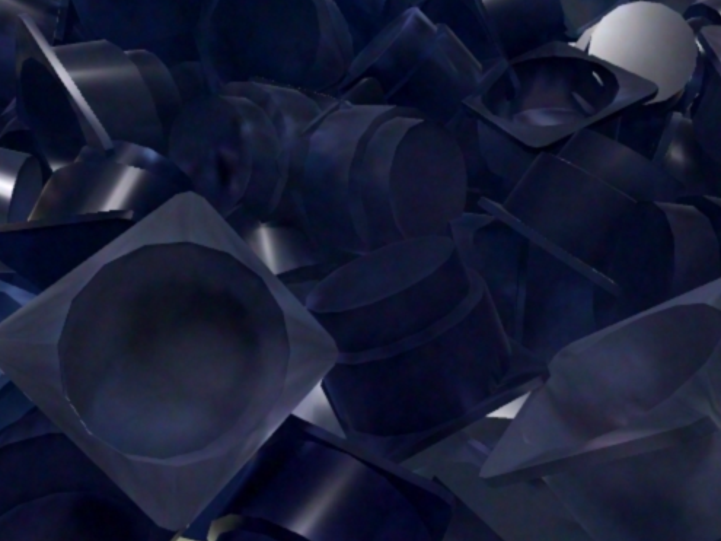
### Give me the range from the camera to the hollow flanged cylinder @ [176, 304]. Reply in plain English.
The hollow flanged cylinder @ [176, 304] sits 12.0 cm from the camera.

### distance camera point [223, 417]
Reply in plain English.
The picture puts point [223, 417] at a depth of 11.8 cm.

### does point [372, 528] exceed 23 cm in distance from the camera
No

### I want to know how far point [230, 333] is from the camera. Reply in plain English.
The range from the camera to point [230, 333] is 12.3 cm.

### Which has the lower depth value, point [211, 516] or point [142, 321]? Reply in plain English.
Of the two, point [211, 516] and point [142, 321], the one nearest the camera is point [142, 321].

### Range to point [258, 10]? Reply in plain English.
Seen from the camera, point [258, 10] lies at a depth of 19.0 cm.

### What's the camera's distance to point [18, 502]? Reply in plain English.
The camera sees point [18, 502] at a depth of 12.3 cm.

